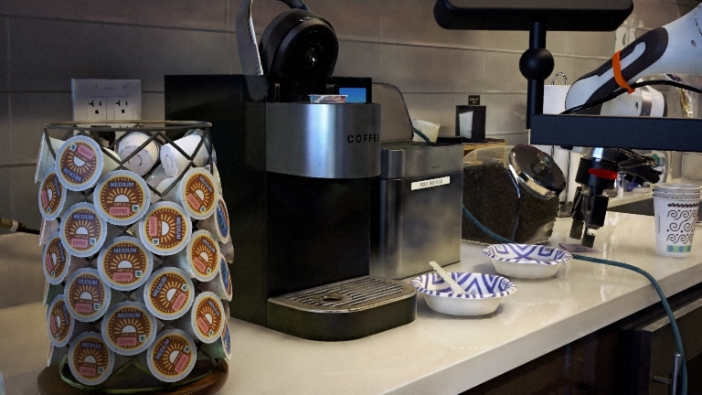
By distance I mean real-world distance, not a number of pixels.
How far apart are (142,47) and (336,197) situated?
16.64 inches

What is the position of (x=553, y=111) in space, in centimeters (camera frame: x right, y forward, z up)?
(49.5, 207.3, 21.1)

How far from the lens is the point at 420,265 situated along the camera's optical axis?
1426 millimetres

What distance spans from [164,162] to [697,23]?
87.2 cm

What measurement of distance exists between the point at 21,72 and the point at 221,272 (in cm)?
53.6

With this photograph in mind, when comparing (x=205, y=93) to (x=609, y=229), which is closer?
(x=205, y=93)

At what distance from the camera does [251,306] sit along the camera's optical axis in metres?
1.118

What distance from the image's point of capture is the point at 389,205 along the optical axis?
1.360 meters

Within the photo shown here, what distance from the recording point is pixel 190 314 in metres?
0.823

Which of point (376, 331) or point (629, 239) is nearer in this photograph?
point (376, 331)

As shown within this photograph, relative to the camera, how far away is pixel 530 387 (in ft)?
3.737

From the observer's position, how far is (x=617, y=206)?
2.459m

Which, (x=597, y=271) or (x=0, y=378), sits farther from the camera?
(x=597, y=271)

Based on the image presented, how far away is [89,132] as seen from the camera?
50.22 inches

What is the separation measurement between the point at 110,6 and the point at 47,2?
10.2cm

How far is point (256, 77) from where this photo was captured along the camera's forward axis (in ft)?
3.523

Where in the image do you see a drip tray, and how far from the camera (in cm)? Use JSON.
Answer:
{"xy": [356, 298], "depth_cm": 110.1}

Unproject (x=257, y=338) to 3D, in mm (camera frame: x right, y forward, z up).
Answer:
(-117, 1059, -176)
